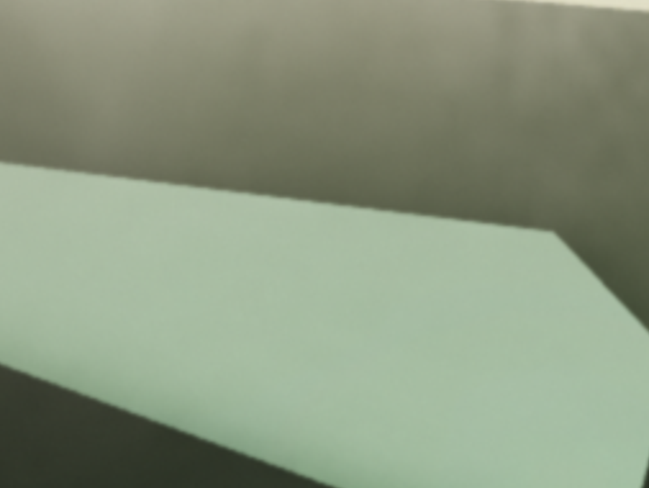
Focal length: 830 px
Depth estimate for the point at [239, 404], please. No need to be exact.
I'd say 0.07 meters.
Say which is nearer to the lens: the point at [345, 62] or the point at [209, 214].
The point at [209, 214], I think.
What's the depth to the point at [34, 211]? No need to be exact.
I'd estimate 0.09 meters.
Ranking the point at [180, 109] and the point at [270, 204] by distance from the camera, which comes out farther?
The point at [180, 109] lies farther out.
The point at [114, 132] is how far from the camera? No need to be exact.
Roughly 0.12 meters.
